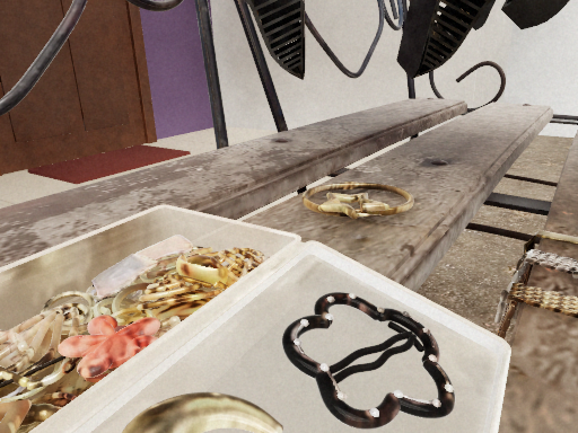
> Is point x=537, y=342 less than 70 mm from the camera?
No.
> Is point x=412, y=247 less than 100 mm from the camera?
No.
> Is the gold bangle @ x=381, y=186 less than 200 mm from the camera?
No.
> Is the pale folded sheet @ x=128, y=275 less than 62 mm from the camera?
No.
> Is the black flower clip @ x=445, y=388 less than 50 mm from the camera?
No.
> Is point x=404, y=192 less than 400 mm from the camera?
Yes.
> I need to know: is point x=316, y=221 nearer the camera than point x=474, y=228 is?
Yes.
